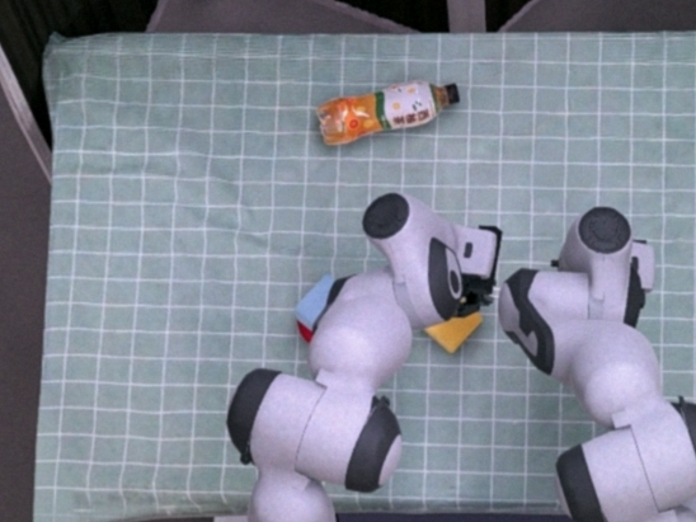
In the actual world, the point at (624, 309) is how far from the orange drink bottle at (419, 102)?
roughly 0.59m

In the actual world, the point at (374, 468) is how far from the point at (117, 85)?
roughly 1.07m

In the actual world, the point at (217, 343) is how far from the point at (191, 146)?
roughly 0.30m

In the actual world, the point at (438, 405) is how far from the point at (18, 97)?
roughly 0.77m

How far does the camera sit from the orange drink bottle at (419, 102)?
It's roughly 4.42m from the lens.

